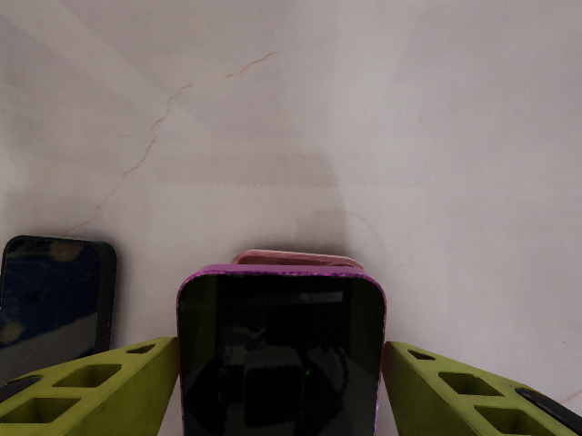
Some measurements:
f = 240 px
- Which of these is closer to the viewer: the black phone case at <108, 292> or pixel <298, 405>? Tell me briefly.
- It's pixel <298, 405>.
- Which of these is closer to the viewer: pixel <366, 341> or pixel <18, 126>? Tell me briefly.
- It's pixel <366, 341>.
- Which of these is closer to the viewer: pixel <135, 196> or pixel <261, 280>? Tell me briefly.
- It's pixel <261, 280>.
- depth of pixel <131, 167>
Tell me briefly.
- About 6.2 inches.
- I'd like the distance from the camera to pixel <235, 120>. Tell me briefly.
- Looks like 5.9 inches.
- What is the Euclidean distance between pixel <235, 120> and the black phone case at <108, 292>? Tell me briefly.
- Around 5.2 inches.
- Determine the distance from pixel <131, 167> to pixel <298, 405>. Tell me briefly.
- ~6.4 inches
